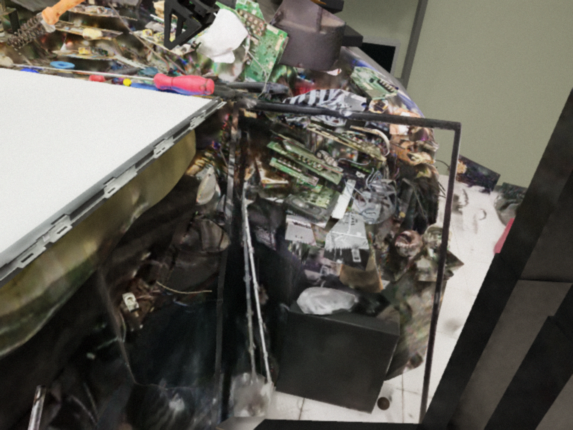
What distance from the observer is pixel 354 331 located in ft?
3.632

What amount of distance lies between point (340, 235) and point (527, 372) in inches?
25.56

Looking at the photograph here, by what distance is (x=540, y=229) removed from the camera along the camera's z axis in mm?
367

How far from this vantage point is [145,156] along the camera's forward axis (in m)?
0.454

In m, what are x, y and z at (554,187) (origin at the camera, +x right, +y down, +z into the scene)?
(0.237, -0.025, 0.353)

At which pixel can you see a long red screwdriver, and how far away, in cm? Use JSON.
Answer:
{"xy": [199, 86], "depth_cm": 76.5}

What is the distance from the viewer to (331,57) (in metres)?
1.016

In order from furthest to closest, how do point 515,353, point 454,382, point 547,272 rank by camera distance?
1. point 454,382
2. point 515,353
3. point 547,272

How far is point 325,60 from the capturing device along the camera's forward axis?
101.8 centimetres

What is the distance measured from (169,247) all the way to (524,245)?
0.724m

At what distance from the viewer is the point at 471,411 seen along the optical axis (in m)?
0.491

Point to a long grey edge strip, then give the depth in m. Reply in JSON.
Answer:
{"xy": [15, 248], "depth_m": 0.292}

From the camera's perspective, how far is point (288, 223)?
39.55 inches

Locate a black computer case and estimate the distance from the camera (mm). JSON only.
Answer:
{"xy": [349, 374], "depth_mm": 1179}

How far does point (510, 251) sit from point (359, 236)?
0.600m

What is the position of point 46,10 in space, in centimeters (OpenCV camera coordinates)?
(-48.9, -41.8, 81.6)

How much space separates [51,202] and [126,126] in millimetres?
215

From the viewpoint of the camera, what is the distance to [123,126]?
1.791ft

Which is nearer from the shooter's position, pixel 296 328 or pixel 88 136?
pixel 88 136

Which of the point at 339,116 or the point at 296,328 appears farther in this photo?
the point at 296,328
